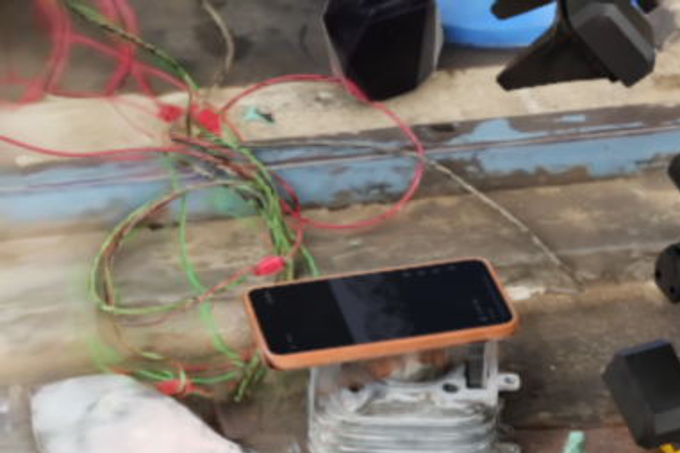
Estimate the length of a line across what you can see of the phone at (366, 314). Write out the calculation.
Physical size ≈ 17.1 cm
Endpoints: (251, 331), (506, 294)
Apparent size = √((506 - 251)² + (331 - 294)²) = 258 px
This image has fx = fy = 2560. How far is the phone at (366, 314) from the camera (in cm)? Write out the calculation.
Distance from the camera = focal length × physical size / apparent size = 2560 × 17.1 / 258 = 169.7 cm
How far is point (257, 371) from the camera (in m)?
1.77
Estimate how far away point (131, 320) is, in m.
1.77
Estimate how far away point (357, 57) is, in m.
1.86
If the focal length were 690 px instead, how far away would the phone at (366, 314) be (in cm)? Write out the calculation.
Distance from the camera = focal length × physical size / apparent size = 690 × 17.1 / 258 = 45.7 cm
